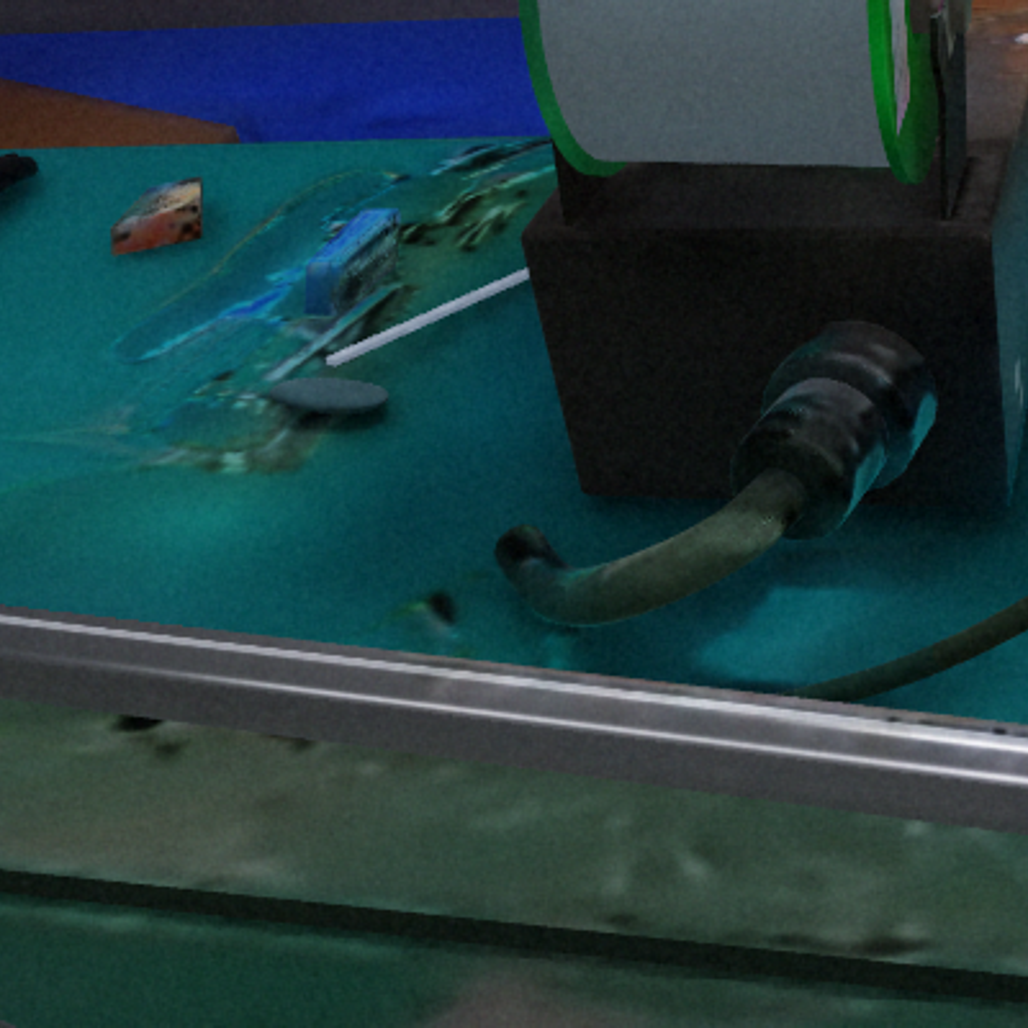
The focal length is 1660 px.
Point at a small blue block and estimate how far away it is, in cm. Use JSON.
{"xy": [330, 289], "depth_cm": 48.0}
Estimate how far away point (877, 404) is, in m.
0.321
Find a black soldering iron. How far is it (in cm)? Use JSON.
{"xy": [1, 170], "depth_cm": 58.5}
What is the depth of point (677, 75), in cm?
30.6
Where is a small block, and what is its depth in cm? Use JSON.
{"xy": [158, 219], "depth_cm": 53.8}
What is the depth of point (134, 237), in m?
0.540
